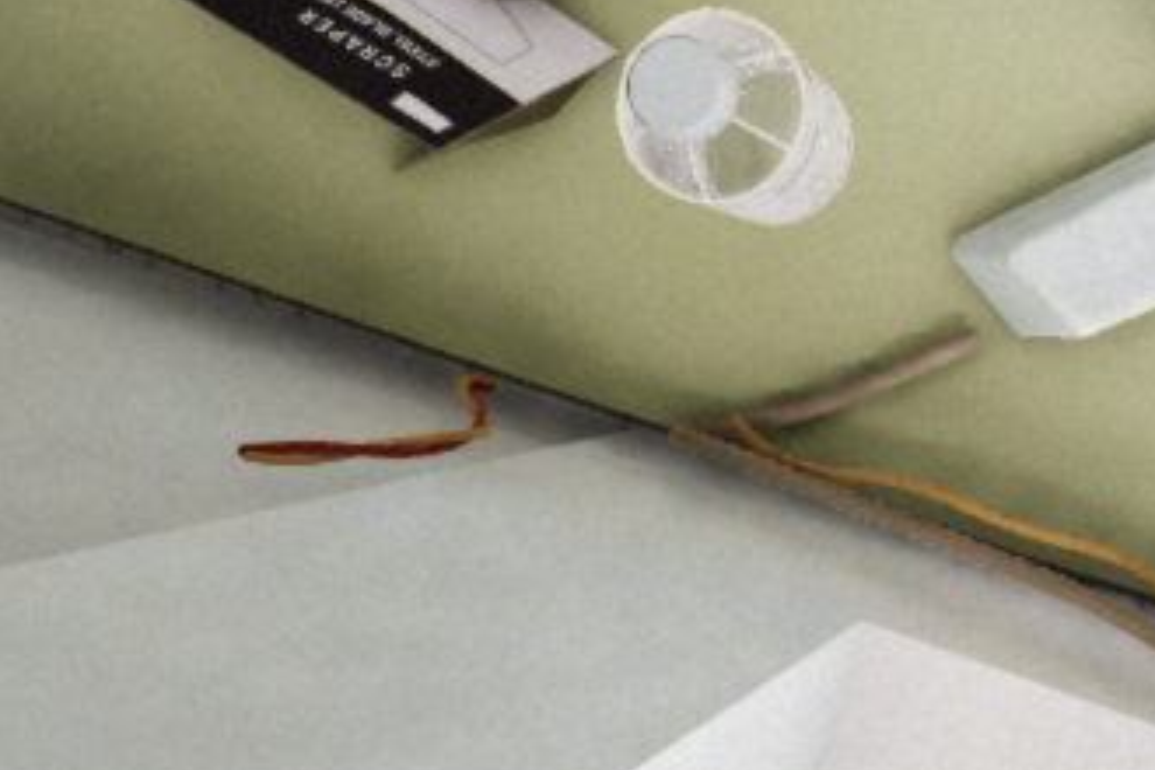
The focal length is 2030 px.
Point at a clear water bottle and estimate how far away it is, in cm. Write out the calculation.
Position in the image: (782, 176)
Edges: (665, 192), (801, 56)
Span in the image = sqrt((801 - 665)^2 + (192 - 56)^2) = 192 px
Actual span ≈ 6.4 cm
Distance from the camera = focal length * actual span / span in the image = 2030 * 6.4 / 192 = 67.7 cm
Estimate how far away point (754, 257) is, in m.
0.827
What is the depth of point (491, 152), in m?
0.876
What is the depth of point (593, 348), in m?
0.855
